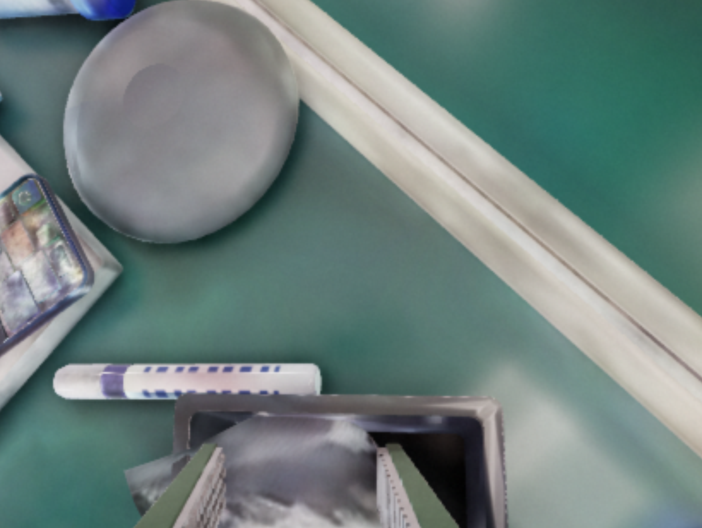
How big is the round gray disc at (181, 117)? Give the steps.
True size ≈ 12.6 cm
Endpoints: (90, 209), (270, 29)
Size in the image = √((270 − 90)² + (209 − 29)²) = 255 px
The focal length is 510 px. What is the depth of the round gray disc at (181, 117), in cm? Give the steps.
Depth = focal length × true size ÷ size in the image = 510 × 12.6 ÷ 255 = 25.2 cm
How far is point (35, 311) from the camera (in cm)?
25.1
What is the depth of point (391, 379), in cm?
22.7
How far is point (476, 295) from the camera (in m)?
0.22
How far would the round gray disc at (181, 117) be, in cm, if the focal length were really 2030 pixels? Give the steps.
Depth = focal length × true size ÷ size in the image = 2030 × 12.6 ÷ 255 = 100.3 cm
